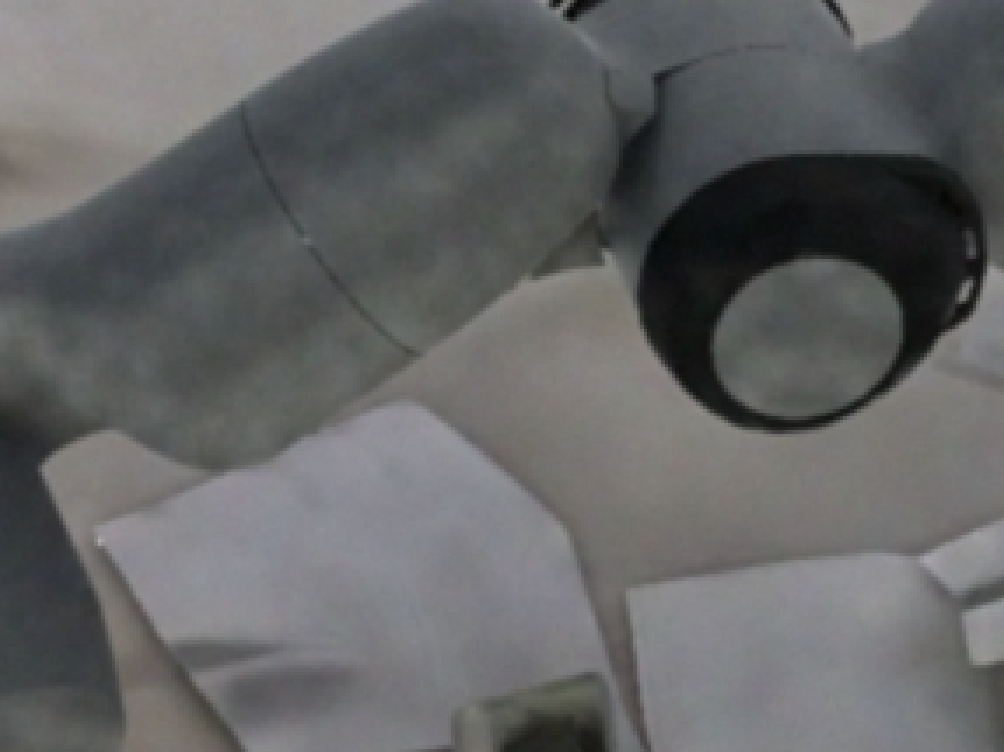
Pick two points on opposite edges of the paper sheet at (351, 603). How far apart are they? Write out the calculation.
Real span: about 16.3 cm
Edge pixels: (183, 671), (558, 521)
Span in pixels = sqrt((558 - 183)^2 + (671 - 521)^2) = 404 px
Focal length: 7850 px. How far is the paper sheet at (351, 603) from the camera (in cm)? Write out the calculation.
Distance = focal length * real span / span in pixels = 7850 * 16.3 / 404 = 316.7 cm
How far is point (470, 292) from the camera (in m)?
2.715
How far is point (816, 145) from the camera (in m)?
2.705
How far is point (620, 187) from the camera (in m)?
2.735
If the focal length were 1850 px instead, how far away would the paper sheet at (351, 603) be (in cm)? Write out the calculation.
Distance = focal length * real span / span in pixels = 1850 * 16.3 / 404 = 74.6 cm
